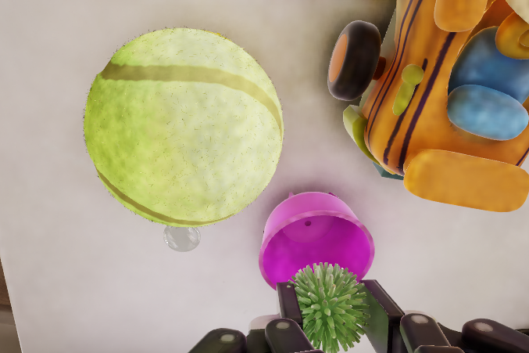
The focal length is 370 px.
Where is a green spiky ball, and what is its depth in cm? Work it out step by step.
Pixel: (321, 293)
Edge pixels: (319, 262), (347, 351)
Span in the image = √((347 - 319)² + (351 - 262)²) = 93 px
True span ≈ 3.9 cm
Depth = focal length × true span / span in the image = 370 × 3.9 / 93 = 15.5 cm
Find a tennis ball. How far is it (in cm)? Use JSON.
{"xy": [174, 106], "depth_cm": 9.3}
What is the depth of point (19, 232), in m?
0.208
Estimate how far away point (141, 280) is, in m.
0.235
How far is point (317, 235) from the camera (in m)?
0.217
